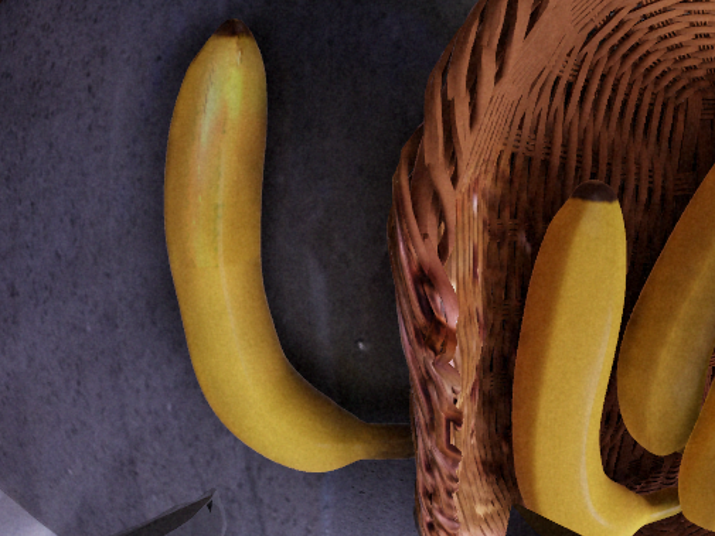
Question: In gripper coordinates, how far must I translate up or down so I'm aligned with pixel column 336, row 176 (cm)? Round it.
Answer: Shift 7 cm up.

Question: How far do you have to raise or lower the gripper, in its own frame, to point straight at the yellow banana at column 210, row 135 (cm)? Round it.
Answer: Shift 9 cm up.

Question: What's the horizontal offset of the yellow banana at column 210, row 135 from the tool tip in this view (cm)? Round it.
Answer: It comes to 5 cm left.

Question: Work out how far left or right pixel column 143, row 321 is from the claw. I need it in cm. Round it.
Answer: It's 12 cm left.

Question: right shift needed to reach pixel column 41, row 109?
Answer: no

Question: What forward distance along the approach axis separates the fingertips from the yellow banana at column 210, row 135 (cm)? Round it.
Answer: 7 cm in the pointing direction.

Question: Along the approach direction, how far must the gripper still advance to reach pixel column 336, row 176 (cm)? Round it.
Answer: 10 cm.

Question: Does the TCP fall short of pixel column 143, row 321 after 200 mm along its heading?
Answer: no

